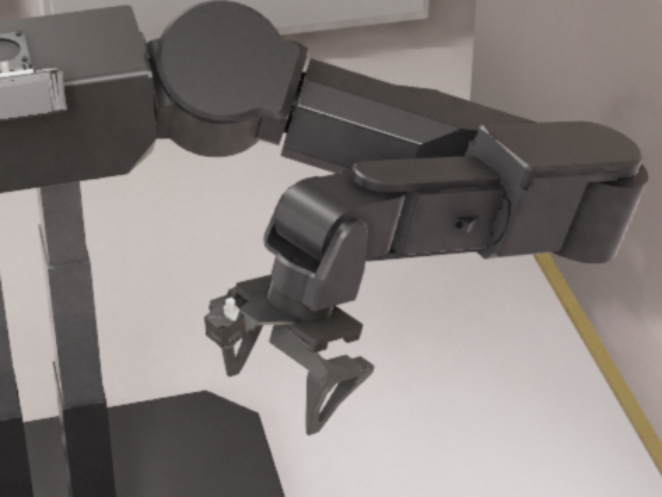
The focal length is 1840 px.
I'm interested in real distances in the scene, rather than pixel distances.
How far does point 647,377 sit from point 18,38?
1.434 m

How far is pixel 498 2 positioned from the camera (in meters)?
3.163

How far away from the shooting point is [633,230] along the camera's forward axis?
276.5 cm

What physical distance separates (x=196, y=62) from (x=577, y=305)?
1.498 metres

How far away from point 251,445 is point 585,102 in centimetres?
79.5

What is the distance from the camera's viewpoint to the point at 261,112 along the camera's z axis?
5.480ft

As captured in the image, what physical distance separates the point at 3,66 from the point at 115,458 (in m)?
1.012

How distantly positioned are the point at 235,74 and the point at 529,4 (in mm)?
1427

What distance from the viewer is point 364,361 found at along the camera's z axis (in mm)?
1588

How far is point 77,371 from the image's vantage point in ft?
6.646

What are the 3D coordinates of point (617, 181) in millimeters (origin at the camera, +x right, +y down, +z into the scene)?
(266, -62, 1700)

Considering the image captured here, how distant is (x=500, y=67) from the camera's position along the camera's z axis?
3219mm

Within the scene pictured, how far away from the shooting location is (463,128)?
170.3 cm

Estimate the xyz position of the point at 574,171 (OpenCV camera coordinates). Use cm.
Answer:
(22.0, -6.9, 165.6)

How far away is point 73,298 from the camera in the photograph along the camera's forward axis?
1.957 m

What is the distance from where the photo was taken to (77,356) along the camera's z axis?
201.1 cm

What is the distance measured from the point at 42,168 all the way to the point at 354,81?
0.301m

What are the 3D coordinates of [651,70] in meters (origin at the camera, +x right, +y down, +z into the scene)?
(0.454, -0.252, 2.591)
